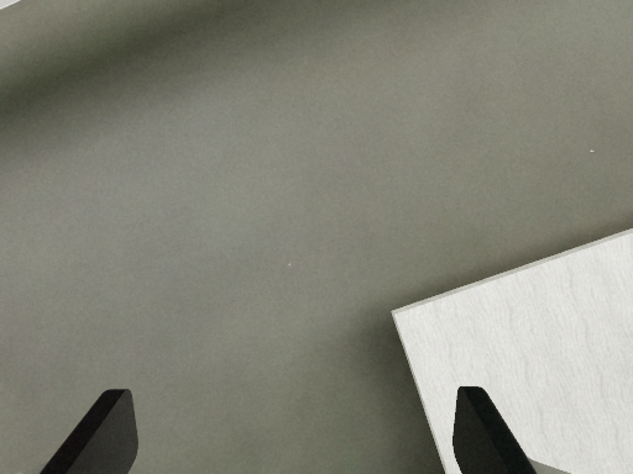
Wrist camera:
Does the end effector need a leftward or rightward shift to align with the point at (448, 421)?
Answer: right
Quick check: fingertips to the point at (475, 383), along the approach axis, how far? Measure in mm. Number only.
Answer: 318
What distance is the point at (458, 300) from the robot's fingertips? Measure in mm. Number only.
Answer: 401
How far above or below the gripper's pointing line does the point at (448, 421) sit in the in-hand camera? Measure in mm. Number only. Count down as positive.
Answer: 263
Can you tell how far the point at (448, 421) is from the camera? Measure in mm. Number only.
Answer: 493
lateral delta fingertips to the point at (475, 383)
Measure in mm. Number only. Positive means right.
Answer: 192
